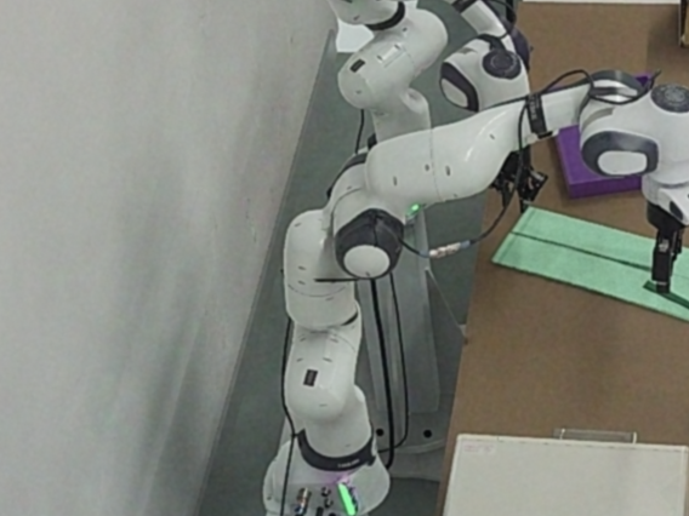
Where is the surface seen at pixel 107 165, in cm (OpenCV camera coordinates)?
(-42.9, -16.8, 365.4)

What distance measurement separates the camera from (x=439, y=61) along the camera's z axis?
17.853 feet

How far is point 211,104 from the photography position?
4.330 metres

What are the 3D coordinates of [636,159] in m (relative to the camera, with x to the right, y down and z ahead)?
(0.423, -0.143, 2.920)

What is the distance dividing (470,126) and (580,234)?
82.7 centimetres

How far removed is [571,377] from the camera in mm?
3509

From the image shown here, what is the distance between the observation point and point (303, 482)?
3469 mm

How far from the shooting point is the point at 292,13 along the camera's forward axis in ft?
16.558

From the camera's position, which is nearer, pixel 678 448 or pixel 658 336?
pixel 678 448

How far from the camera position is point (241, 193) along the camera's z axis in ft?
15.097

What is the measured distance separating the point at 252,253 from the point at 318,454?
1348 millimetres

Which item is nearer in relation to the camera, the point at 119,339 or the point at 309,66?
the point at 119,339

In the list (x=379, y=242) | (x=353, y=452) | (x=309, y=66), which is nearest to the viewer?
(x=379, y=242)

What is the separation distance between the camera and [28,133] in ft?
10.696

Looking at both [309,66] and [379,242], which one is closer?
[379,242]

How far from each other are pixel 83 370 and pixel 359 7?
856 millimetres

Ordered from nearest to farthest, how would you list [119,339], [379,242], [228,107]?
[379,242] → [119,339] → [228,107]

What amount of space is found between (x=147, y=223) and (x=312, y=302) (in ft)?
2.703

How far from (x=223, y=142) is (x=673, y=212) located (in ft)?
5.428

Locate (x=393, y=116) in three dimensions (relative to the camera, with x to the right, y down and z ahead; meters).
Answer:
(0.095, -0.272, 3.885)

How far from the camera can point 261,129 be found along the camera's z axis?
4.763 m

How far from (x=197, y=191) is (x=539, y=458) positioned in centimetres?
134.4

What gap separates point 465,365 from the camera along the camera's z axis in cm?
356.1
